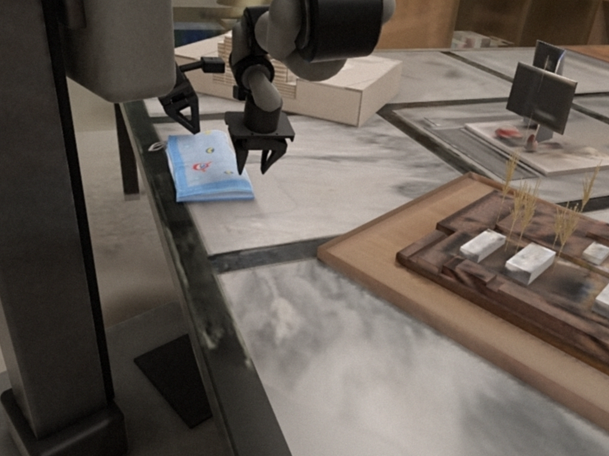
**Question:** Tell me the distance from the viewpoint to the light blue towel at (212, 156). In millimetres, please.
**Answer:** Its depth is about 1040 mm.

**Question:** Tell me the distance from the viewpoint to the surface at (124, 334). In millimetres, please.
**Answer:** Its depth is about 1081 mm.

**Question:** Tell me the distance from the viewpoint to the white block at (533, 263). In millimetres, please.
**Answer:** Its depth is about 718 mm.

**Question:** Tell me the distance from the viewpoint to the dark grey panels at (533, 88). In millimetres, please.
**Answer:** Its depth is about 1101 mm.

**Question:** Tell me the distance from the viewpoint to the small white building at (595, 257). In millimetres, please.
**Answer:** Its depth is about 744 mm.

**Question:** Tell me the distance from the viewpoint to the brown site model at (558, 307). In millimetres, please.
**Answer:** Its depth is about 658 mm.

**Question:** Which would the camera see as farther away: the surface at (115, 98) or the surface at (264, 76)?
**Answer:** It would be the surface at (264, 76).

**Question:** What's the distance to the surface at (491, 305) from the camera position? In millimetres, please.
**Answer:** The camera is 692 mm from the surface at (491, 305).

